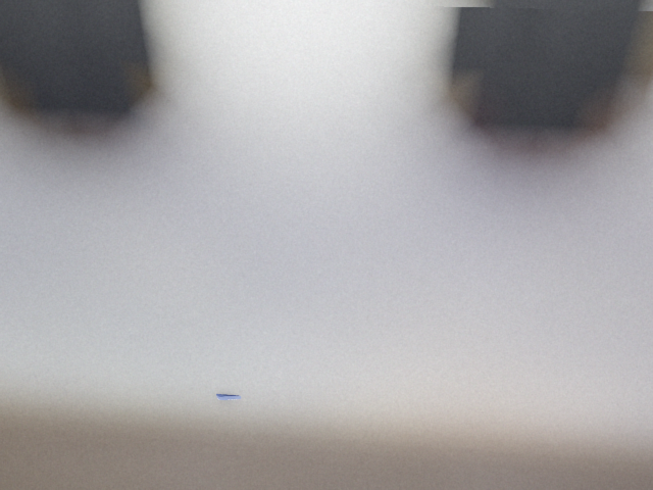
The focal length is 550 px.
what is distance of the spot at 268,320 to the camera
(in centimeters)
54.8 centimeters
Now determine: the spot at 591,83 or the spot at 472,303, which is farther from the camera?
The spot at 472,303
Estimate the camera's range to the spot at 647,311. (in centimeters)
50.6 centimeters
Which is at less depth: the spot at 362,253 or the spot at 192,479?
The spot at 362,253
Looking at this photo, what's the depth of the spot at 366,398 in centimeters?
59.7 centimeters
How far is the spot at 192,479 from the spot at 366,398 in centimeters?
27.5 centimeters
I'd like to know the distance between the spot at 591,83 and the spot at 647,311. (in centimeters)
23.3 centimeters
